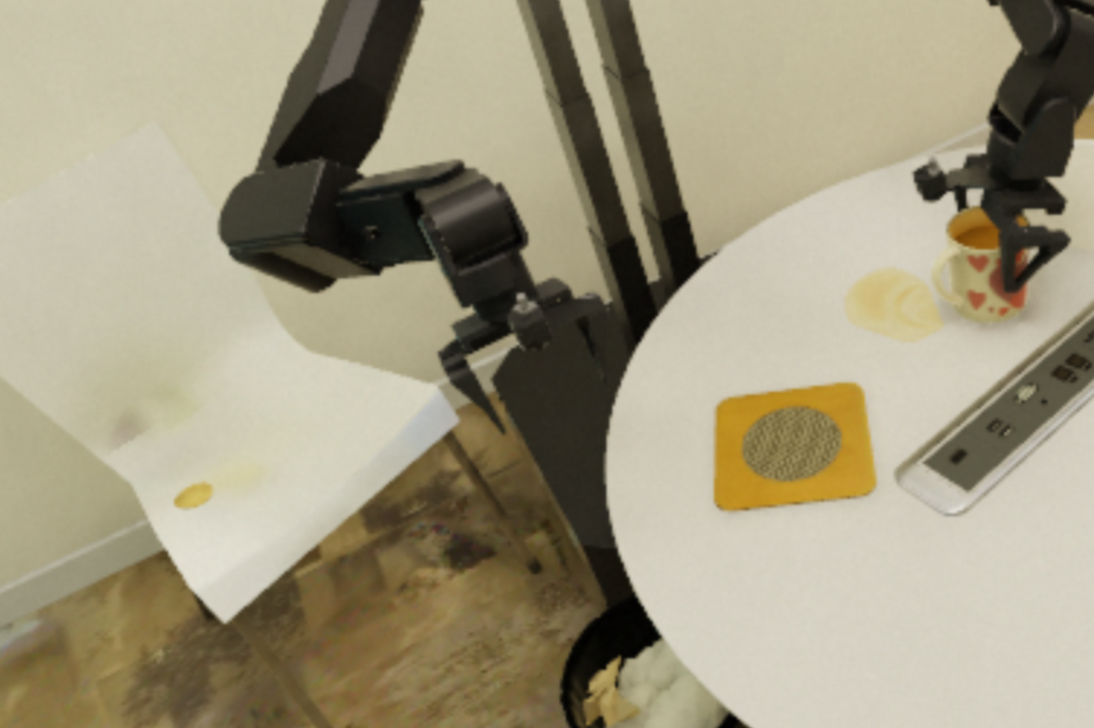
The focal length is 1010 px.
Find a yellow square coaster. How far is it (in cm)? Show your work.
Location: (808, 445)
Edges: (714, 455), (870, 438)
Size in the image = √((870 − 714)² + (455 − 438)²) = 157 px
Physical size ≈ 15.3 cm
Distance from the camera = focal length × physical size ÷ size in the image = 1010 × 15.3 ÷ 157 = 98.4 cm
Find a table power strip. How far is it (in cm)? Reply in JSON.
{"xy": [1078, 361], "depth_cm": 99.2}
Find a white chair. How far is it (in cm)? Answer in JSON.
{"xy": [114, 282], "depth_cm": 163.6}
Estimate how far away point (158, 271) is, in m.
1.676
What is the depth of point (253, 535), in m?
1.456
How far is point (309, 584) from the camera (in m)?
1.961
